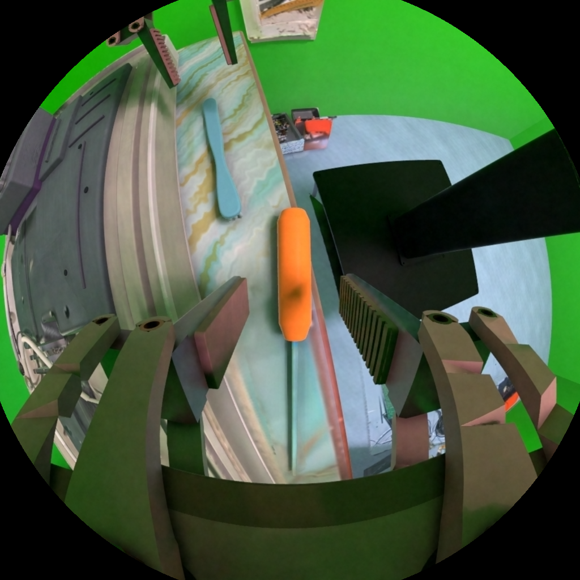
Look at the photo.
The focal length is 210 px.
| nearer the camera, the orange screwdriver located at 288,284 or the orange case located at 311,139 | the orange screwdriver |
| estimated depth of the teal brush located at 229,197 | 14.0 cm |
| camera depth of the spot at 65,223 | 11.1 cm |
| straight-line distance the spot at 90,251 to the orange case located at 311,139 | 100.9 cm |
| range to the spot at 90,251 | 11.3 cm |
